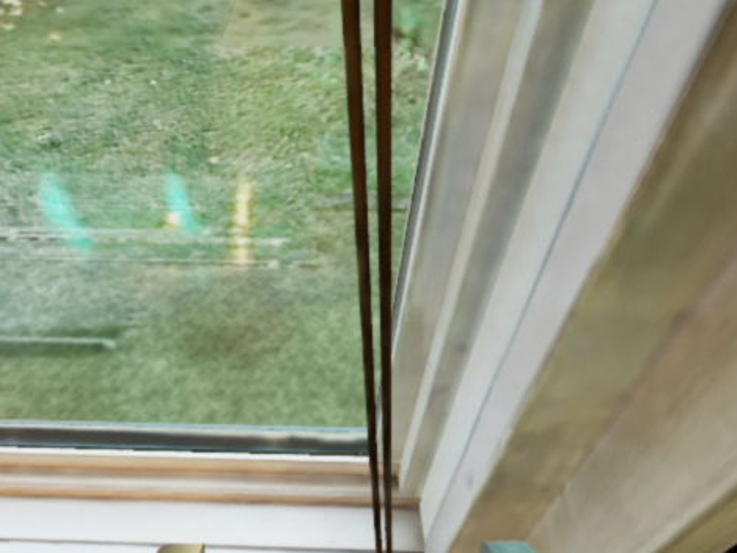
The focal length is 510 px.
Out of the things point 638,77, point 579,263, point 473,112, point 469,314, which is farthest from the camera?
point 469,314

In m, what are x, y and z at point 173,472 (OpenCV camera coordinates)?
(-0.123, 0.120, 0.319)

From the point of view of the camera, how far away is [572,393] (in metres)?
0.171

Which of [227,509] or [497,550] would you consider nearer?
[497,550]

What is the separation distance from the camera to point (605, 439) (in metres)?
0.186

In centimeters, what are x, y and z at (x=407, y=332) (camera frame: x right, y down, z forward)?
(1.5, 2.4, 23.9)

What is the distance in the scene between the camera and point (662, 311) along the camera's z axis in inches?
5.73

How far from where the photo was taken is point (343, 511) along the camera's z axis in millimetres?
326

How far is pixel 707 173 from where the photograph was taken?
114mm

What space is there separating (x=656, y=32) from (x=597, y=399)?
0.362 ft

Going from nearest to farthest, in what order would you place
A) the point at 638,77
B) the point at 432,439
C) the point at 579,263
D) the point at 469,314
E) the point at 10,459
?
the point at 638,77 → the point at 579,263 → the point at 469,314 → the point at 432,439 → the point at 10,459

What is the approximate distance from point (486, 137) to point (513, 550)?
120 mm

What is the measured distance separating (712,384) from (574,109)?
0.245 feet

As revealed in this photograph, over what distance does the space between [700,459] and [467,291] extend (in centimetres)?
8.2

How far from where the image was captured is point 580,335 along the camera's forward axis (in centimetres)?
15.1

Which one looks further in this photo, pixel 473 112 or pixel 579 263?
pixel 473 112

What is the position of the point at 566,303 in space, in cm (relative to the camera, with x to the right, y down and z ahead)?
(5.1, 0.6, 14.6)

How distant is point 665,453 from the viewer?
15.8 cm

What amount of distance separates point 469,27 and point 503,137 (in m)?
0.033

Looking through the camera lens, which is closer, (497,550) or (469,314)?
(497,550)

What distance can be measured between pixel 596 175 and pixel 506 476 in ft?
0.418

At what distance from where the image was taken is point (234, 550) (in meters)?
0.304

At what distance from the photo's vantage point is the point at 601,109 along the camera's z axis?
127 mm
